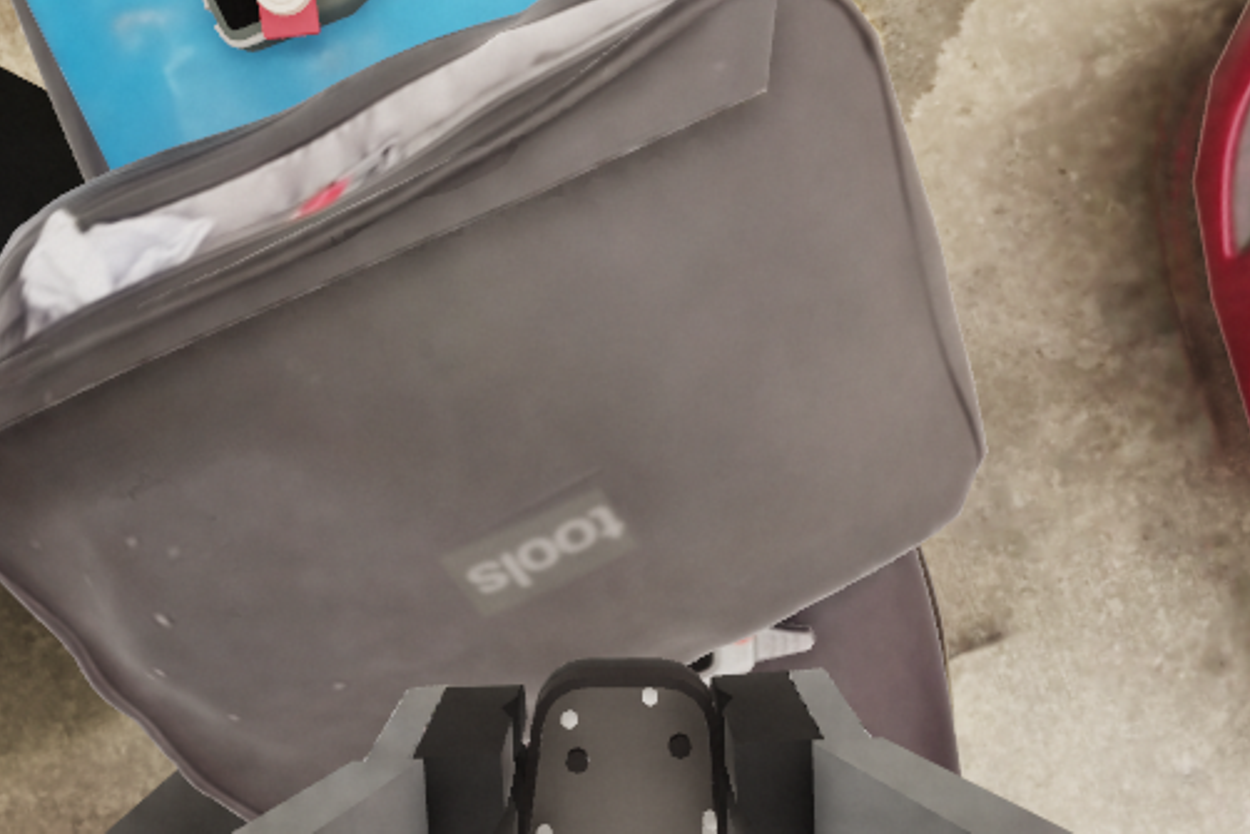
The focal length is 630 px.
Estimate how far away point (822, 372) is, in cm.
15.0
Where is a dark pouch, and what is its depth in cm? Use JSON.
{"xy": [636, 277], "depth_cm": 12.6}
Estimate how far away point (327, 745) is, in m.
0.16
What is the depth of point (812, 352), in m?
0.15
